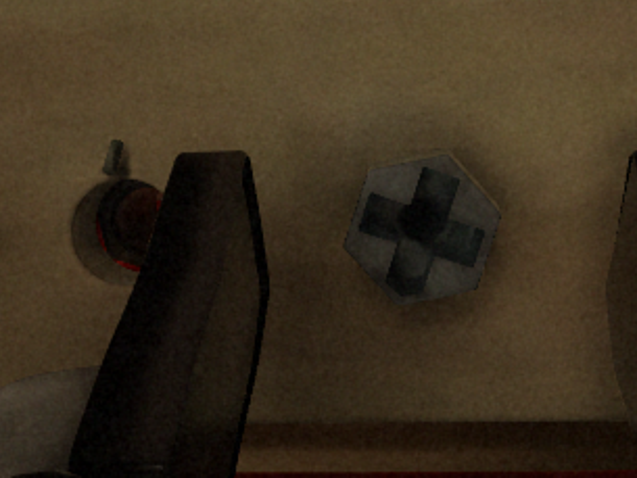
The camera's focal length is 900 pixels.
How far does the camera sit from the gray hexagonal block seen at [431, 211] (inches)? Roughly is fine.
=> 5
Verify: width of the gray hexagonal block seen at [431, 211] > 1.3 in? Answer yes or no.
=> No.
